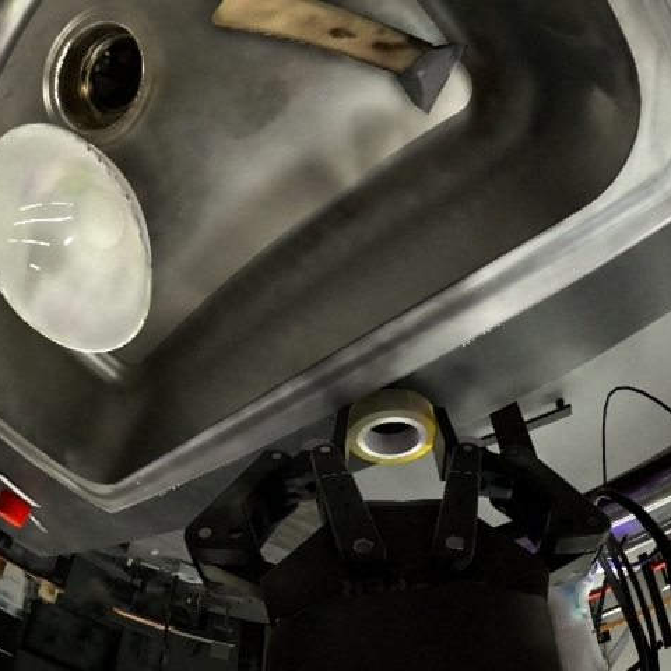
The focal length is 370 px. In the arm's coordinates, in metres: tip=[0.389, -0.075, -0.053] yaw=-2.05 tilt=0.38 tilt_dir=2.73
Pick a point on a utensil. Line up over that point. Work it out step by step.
Utensil: pixel (375, 46)
Where the gripper would land: (390, 415)
Gap right in the picture ≈ -0.006 m
Gap up in the picture ≈ 0.182 m
Picture right, in the arm's axes = (cos(yaw), sin(yaw)) = (cos(-2.05), sin(-2.05)) = (-0.461, -0.887)
Picture up, in the arm's axes = (-sin(yaw), cos(yaw)) = (0.887, -0.461)
Move = gap right × picture right + gap up × picture up = -0.006 × (-0.461, -0.887) + 0.182 × (0.887, -0.461) = (0.164, -0.079) m
Goal = tip + move = (0.389, -0.075) + (0.164, -0.079) = (0.553, -0.154) m
Distance to move = √(0.164² + (-0.079)²) = 0.182 m
Lined up to begin with (within 0.02 m)? 0.182 ≥ 0.02, so no
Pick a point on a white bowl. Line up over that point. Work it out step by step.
White bowl: pixel (84, 266)
Where the gripper would land: (390, 415)
Gap right in the picture ≈ -0.251 m
Gap up in the picture ≈ 0.049 m
Picture right, in the arm's axes = (cos(yaw), sin(yaw)) = (cos(-2.05), sin(-2.05)) = (-0.461, -0.887)
Picture up, in the arm's axes = (-sin(yaw), cos(yaw)) = (0.887, -0.461)
Move = gap right × picture right + gap up × picture up = -0.251 × (-0.461, -0.887) + 0.049 × (0.887, -0.461) = (0.159, 0.200) m
Goal = tip + move = (0.389, -0.075) + (0.159, 0.200) = (0.548, 0.125) m
Distance to move = √(0.159² + 0.200²) = 0.256 m
Lined up to begin with (within 0.02 m)? 0.256 ≥ 0.02, so no
